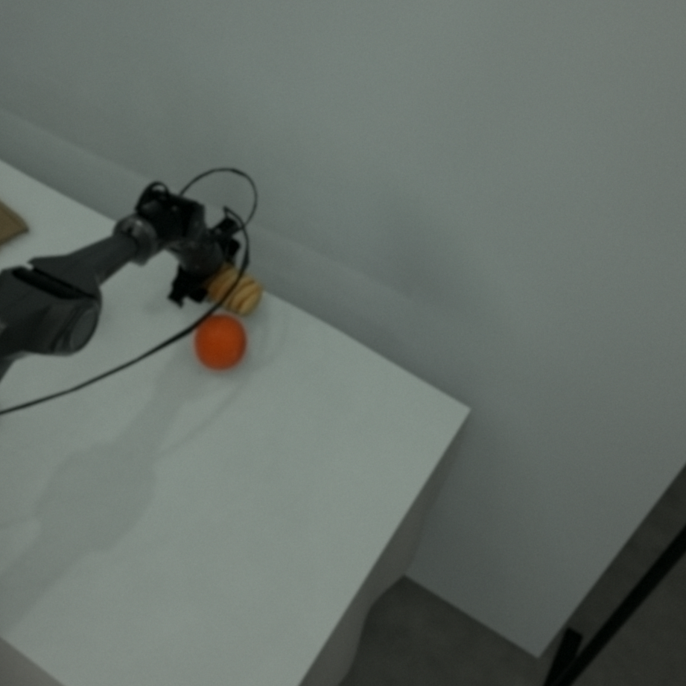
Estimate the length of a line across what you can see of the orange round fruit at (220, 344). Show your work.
Physical size ≈ 7.8 cm
Opposite edges: (220, 314), (220, 370)
Size in pixels = 370 − 314 = 56 px
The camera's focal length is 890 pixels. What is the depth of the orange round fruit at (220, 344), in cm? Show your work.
Depth = focal length × physical size ÷ size in pixels = 890 × 7.8 ÷ 56 = 124.0 cm
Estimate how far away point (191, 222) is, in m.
1.078
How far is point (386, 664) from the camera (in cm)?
178.0
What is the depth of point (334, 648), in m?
1.046
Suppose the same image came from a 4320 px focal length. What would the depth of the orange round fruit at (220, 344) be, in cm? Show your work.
Depth = focal length × physical size ÷ size in pixels = 4320 × 7.8 ÷ 56 = 601.7 cm
